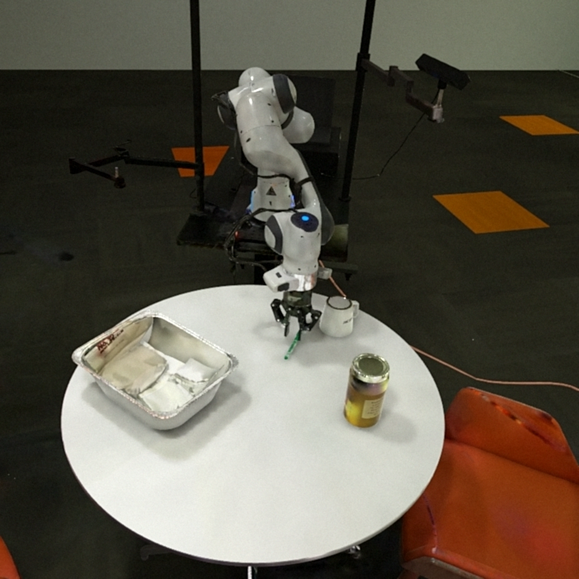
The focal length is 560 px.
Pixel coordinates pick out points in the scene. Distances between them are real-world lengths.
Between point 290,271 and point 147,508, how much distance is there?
60.6 centimetres

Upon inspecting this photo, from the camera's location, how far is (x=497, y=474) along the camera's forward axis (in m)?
1.539

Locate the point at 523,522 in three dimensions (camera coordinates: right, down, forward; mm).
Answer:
(600, 596, 1426)

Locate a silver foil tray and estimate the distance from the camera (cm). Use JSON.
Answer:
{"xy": [203, 350], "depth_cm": 135.6}

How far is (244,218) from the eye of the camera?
1354 mm

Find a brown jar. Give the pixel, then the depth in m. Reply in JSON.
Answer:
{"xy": [371, 402], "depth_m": 1.232}

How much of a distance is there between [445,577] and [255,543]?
1.591 feet

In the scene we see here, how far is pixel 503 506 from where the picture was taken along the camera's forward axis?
57.39 inches

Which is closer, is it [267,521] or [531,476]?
[267,521]

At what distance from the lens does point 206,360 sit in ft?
4.454

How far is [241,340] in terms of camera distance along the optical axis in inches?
59.75

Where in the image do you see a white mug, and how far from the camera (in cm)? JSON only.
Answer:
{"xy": [332, 326], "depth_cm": 154.2}

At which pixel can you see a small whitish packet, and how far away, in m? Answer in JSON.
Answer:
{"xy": [194, 378], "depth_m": 1.329}

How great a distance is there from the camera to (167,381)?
1327 millimetres

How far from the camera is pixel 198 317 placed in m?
1.590

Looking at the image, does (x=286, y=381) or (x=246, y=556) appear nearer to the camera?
(x=246, y=556)

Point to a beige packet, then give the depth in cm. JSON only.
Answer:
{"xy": [120, 364], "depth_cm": 134.4}

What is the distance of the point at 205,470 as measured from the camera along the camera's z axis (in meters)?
1.156

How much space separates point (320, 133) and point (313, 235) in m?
1.475

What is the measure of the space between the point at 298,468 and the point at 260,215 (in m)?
1.036

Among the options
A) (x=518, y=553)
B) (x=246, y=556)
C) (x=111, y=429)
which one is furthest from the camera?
(x=518, y=553)

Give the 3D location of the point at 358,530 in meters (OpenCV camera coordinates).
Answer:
(0.132, 0.461, 1.064)
